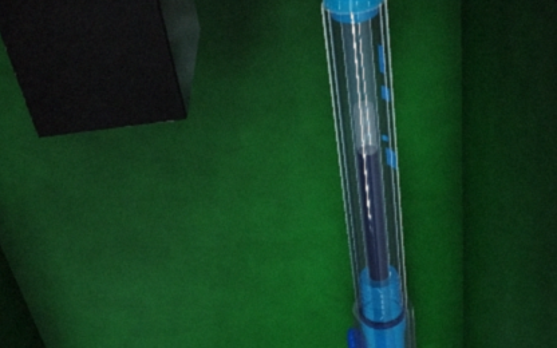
Question: I need to know: is the surface at [509, 138] nearer the camera than the surface at [122, 307] is?
1: No
2: Yes
Answer: 2

Question: How far apart, point to point, are the surface at [301, 285] and the surface at [166, 43]?
1: 6 inches
2: 3 inches
3: 4 inches
Answer: 3

Question: Is the separation between the blue pen at [362, 95] and the camera under 3.7 inches?
1: Yes
2: No
Answer: 2

Question: Which one is closer to the lens, the surface at [533, 317] or the surface at [166, 43], in this image?
1: the surface at [533, 317]
2: the surface at [166, 43]
Answer: 2

Question: What's the depth to the surface at [312, 34]?
1: 6 inches
2: 11 inches
Answer: 1

Question: Estimate depth: the surface at [265, 165].
1: 3 inches
2: 6 inches
Answer: 2

Question: What depth would a depth sensor at the camera report for the surface at [301, 285]?
1: 7 inches
2: 5 inches
Answer: 1

